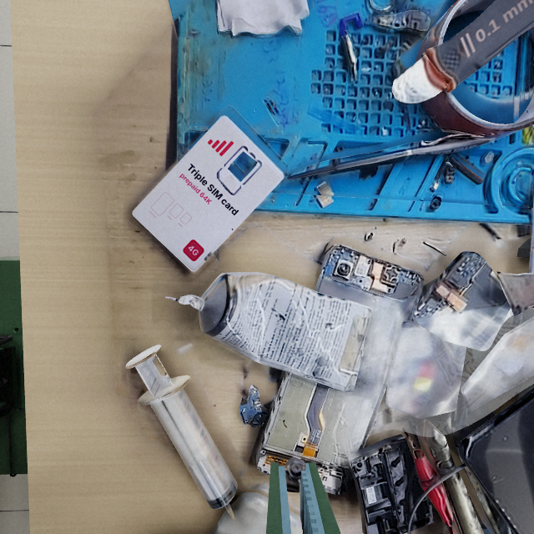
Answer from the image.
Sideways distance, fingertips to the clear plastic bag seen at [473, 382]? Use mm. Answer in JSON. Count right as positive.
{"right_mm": 117}
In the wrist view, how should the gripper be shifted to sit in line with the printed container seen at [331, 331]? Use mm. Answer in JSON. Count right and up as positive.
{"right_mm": 29, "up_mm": 67}
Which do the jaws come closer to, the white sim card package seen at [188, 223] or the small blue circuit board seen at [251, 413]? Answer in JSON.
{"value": "small blue circuit board"}
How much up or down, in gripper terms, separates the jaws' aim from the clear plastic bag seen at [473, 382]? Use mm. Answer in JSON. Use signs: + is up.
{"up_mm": 36}
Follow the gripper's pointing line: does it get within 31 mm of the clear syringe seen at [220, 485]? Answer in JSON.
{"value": false}
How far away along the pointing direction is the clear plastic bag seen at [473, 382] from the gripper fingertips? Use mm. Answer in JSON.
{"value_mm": 46}
